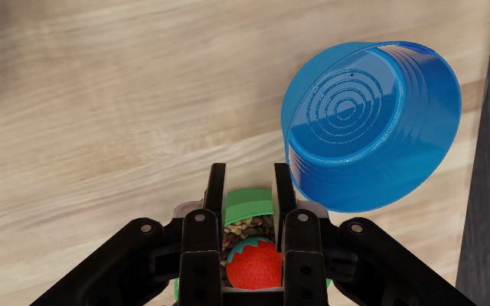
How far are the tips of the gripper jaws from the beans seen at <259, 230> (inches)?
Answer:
5.1 inches
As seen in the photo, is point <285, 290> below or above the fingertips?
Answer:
Below
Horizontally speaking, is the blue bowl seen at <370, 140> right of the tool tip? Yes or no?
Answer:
Yes
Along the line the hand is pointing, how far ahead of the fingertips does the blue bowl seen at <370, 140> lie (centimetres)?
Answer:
12.1 centimetres
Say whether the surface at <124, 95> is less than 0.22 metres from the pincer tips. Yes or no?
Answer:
Yes
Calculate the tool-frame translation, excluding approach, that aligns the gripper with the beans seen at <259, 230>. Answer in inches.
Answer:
Right 0.4 inches; down 3.9 inches
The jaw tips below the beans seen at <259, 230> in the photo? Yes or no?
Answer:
No
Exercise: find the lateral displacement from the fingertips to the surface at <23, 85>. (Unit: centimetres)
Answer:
Left 13.4 centimetres
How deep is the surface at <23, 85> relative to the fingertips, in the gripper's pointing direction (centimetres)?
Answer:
7.3 centimetres
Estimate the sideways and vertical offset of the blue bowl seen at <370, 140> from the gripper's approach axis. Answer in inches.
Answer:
Right 3.7 inches; down 1.7 inches
